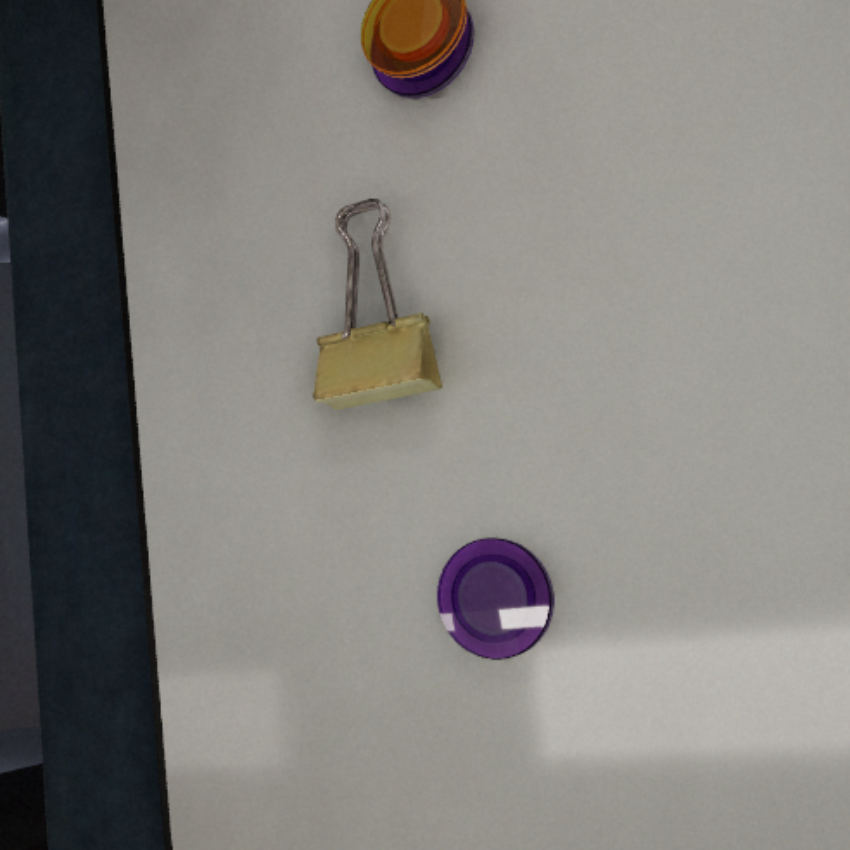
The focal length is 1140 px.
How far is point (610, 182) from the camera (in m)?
0.287
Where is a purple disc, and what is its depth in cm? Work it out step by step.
Pixel: (486, 617)
Edges: (495, 539), (495, 659)
Span in pixels = 659 - 539 = 120 px
Real span ≈ 3.0 cm
Depth = focal length × real span / span in pixels = 1140 × 3.0 / 120 = 28.5 cm
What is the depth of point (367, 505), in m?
0.313
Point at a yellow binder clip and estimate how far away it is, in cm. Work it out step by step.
Pixel: (374, 375)
Edges: (342, 207), (379, 402)
Span in pixels = √((379 - 342)² + (402 - 207)²) = 198 px
Real span ≈ 5.7 cm
Depth = focal length × real span / span in pixels = 1140 × 5.7 / 198 = 32.8 cm
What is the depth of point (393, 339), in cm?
30.4
